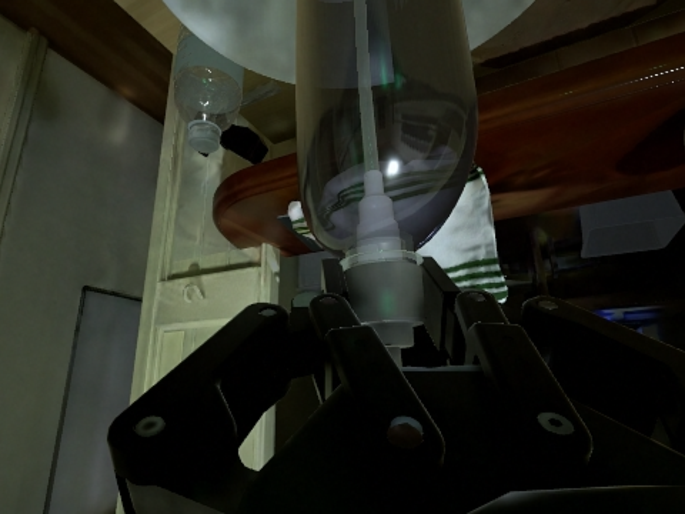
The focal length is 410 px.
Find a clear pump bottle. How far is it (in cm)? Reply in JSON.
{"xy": [378, 133], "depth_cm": 12.4}
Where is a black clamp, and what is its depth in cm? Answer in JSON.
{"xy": [254, 149], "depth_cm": 54.6}
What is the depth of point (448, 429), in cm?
7.8
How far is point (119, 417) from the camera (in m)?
0.079
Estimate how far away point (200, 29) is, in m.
0.301
